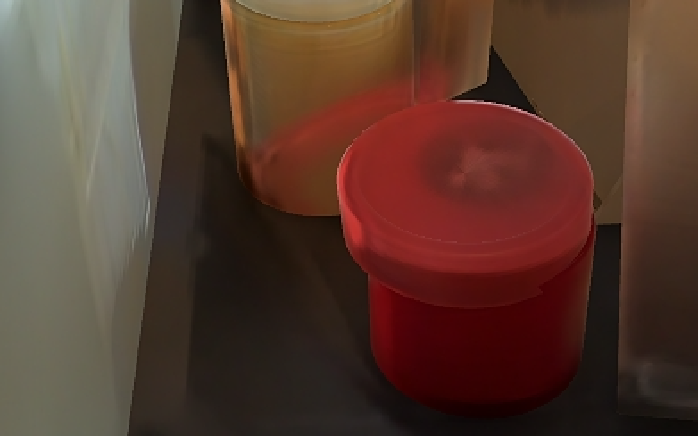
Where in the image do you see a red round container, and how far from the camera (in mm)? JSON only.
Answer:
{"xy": [440, 363], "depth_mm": 405}

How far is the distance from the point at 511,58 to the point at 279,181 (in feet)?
0.466

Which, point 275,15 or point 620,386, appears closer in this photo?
point 620,386

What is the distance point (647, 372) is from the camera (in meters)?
0.409

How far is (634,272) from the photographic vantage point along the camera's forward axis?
39.0cm

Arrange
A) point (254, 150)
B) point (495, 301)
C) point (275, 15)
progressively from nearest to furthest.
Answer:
point (495, 301) < point (275, 15) < point (254, 150)

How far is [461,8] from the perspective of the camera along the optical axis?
53.2cm

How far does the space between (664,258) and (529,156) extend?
5.4 centimetres

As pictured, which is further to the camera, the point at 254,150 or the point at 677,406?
the point at 254,150

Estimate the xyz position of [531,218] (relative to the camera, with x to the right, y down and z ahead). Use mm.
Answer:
(55, 0, 382)

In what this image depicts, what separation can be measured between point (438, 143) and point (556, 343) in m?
0.075

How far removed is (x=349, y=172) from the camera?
399mm

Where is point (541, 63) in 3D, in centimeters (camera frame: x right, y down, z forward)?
(8.3, -6.7, 54.0)

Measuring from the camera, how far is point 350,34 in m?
0.449

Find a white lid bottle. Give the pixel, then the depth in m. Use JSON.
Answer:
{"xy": [275, 108], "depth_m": 0.470}

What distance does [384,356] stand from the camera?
0.427 metres

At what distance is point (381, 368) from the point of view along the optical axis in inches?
17.10

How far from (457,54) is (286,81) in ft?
0.376

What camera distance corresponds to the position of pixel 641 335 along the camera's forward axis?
0.402 metres
